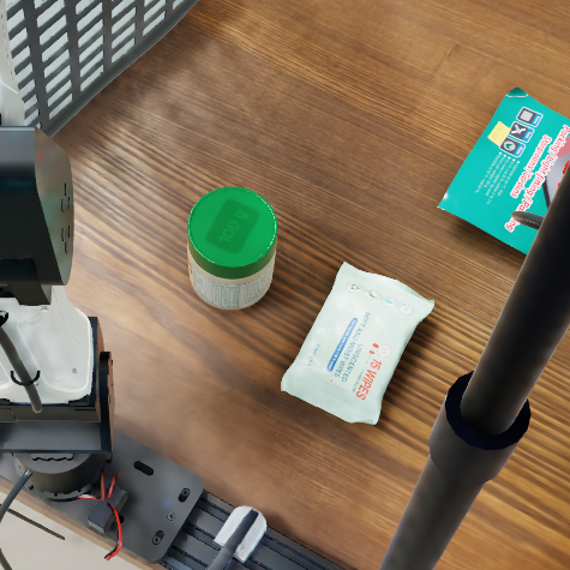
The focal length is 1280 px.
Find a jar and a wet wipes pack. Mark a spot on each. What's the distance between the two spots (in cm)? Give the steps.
Jar: pixel (239, 298), depth ≈ 97.8 cm
Wet wipes pack: pixel (359, 354), depth ≈ 96.5 cm
Difference across the image ≈ 10.0 cm
Depth difference = 97.8 − 96.5 = 1.3 cm
Total distance = √(difference across the image² + depth difference²) = √(10.0² + 1.3²) = 10.1 cm
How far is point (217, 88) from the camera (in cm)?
108.9
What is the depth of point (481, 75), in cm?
110.2
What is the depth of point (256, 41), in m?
1.110
